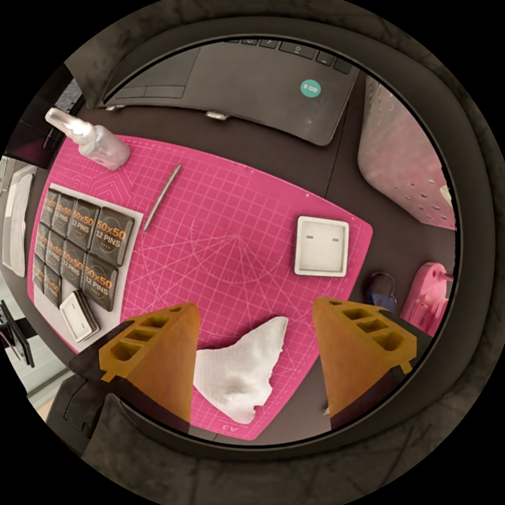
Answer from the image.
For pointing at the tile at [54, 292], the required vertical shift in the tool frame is down.
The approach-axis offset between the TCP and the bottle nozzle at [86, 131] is 5.3 centimetres.
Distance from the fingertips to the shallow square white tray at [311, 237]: 8.5 centimetres.
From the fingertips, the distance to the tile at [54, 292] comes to 27.1 centimetres.
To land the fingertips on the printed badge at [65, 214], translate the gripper 23.1 centimetres left, 4.7 centimetres up and 7.7 centimetres forward.
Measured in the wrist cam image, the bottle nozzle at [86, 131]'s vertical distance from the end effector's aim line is 12.1 centimetres up.
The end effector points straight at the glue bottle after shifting 13.4 centimetres left and 10.0 centimetres up.
